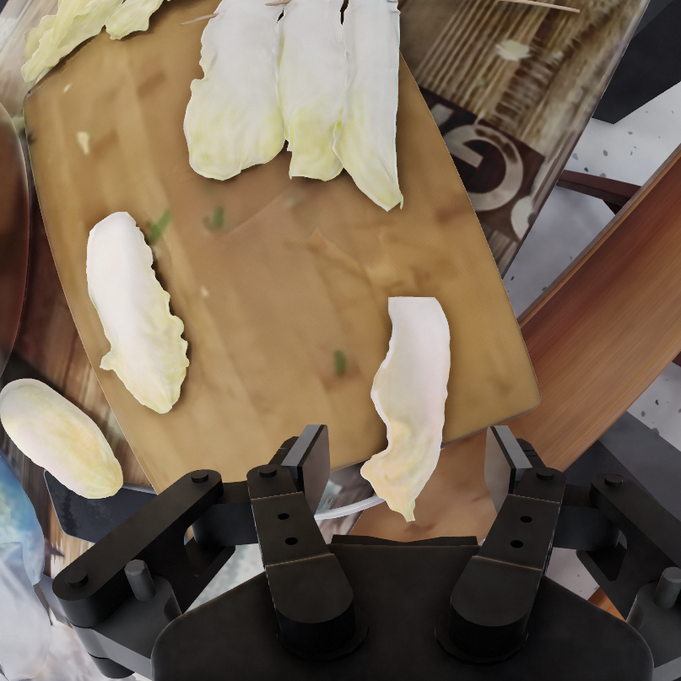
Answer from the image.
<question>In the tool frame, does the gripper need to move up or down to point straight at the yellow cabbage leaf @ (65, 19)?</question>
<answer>up</answer>
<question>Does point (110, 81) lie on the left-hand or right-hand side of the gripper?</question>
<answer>left</answer>
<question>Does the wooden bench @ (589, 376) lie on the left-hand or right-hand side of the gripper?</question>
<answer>right</answer>
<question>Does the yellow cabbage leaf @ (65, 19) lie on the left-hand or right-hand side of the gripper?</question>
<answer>left</answer>
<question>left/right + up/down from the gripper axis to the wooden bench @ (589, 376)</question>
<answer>0.239 m right; 0.069 m down</answer>
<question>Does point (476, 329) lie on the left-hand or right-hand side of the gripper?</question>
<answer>right</answer>
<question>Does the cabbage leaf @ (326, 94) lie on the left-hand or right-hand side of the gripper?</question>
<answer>left</answer>
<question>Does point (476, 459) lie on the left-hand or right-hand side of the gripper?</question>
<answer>right</answer>
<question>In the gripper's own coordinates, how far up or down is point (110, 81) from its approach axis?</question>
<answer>0.202 m up</answer>
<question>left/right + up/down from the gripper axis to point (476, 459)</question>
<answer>0.091 m right; 0.185 m down</answer>
